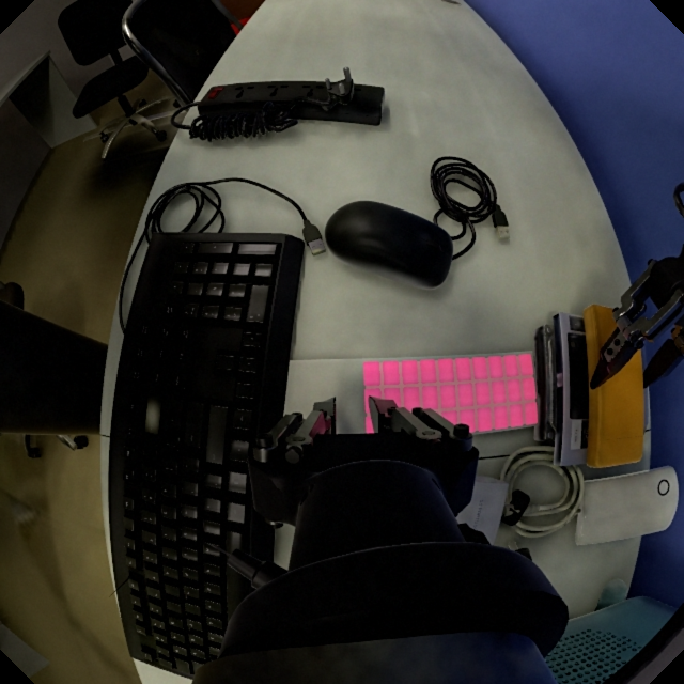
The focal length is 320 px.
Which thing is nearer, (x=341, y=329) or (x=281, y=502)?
(x=281, y=502)

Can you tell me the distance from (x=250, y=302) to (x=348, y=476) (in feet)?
0.601

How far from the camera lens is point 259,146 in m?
0.306

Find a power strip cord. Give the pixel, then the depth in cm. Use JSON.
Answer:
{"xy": [258, 121], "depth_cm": 28.4}

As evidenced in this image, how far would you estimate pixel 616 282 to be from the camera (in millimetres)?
271

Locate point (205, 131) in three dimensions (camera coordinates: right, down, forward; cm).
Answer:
(-15.9, -24.5, 29.0)

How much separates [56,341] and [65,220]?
168.9 cm

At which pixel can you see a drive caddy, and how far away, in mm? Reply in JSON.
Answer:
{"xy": [565, 357], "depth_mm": 217}

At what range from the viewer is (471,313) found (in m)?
0.260

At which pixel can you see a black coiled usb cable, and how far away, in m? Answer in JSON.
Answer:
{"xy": [435, 181], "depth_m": 0.283}

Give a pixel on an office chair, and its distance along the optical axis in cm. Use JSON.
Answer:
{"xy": [111, 89], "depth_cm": 87.0}

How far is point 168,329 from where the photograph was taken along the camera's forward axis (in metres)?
0.230

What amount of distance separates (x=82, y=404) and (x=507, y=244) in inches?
18.81

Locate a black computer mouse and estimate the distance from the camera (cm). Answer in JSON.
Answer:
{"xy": [395, 238], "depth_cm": 23.6}

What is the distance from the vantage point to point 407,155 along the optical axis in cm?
30.3

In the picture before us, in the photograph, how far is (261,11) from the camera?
1.455 ft

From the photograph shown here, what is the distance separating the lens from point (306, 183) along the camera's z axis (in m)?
0.292

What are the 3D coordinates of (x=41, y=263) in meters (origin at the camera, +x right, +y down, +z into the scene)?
(-1.621, -0.423, 1.120)

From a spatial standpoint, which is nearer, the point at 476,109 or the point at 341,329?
the point at 341,329

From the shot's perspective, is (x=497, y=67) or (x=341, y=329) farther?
(x=497, y=67)

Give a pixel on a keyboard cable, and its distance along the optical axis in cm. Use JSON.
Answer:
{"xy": [312, 238], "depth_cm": 26.7}

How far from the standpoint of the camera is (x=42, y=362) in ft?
0.657

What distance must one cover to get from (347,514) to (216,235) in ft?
0.853
